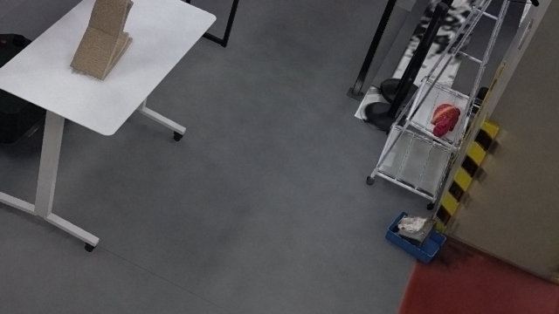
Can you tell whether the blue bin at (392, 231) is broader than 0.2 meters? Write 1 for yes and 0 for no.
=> 1
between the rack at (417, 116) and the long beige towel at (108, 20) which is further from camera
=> Between the rack at (417, 116) and the long beige towel at (108, 20), the one lying at greater depth is the rack.
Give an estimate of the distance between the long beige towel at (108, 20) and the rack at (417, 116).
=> The segment joining the long beige towel at (108, 20) and the rack at (417, 116) has a length of 1.93 meters.
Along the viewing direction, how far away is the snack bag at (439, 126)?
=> The z-distance from the camera to the snack bag at (439, 126) is 5.07 meters.
